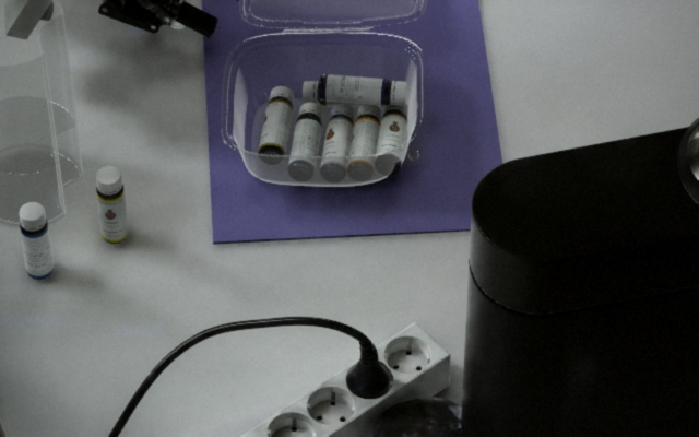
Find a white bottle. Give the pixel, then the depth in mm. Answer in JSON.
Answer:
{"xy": [311, 122], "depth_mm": 2373}

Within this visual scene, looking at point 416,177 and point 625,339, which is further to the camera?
point 416,177

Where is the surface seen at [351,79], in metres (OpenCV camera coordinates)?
(0.001, -0.124, 2.379)

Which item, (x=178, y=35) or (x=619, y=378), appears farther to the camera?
(x=178, y=35)

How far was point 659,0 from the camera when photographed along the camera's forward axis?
251.4cm

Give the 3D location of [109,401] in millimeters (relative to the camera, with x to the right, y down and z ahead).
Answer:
(-198, 151, 2206)

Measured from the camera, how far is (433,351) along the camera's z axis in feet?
7.17

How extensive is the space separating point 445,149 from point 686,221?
0.48 m

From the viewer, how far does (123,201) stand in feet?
7.50

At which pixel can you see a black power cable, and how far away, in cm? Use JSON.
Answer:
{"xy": [123, 415], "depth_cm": 213.7}

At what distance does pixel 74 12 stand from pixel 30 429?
0.49 meters

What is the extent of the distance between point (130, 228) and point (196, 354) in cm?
15.3

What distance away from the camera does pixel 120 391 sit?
2.21 m

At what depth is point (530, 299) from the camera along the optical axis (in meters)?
1.95

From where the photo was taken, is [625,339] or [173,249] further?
[173,249]

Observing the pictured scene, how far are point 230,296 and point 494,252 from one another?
1.334ft

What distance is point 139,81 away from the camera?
2.45m

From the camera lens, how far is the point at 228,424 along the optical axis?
7.185 ft

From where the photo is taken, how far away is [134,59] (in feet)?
8.09
